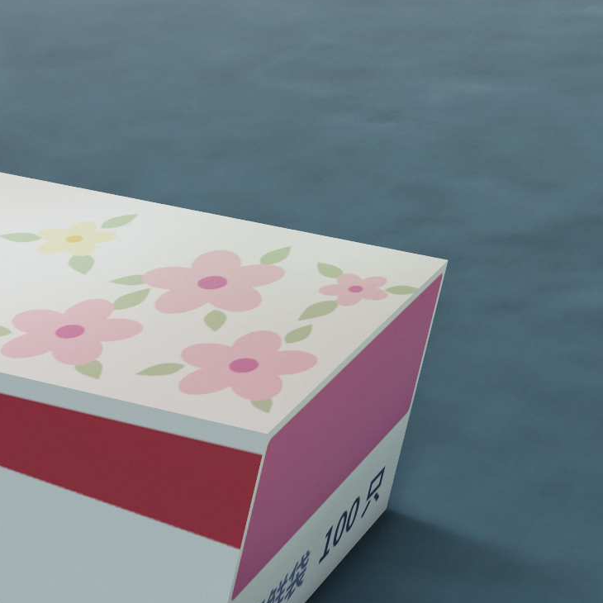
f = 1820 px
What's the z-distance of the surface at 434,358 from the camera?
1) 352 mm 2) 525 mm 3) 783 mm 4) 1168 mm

1

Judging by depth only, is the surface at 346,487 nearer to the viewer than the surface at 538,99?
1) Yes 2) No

1

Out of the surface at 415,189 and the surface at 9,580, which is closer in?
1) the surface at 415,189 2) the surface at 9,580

2

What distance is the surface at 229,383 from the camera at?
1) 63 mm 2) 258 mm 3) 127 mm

2

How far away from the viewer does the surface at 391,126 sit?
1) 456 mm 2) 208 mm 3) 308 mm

1

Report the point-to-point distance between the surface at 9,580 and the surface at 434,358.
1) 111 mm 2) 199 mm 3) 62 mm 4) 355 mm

1

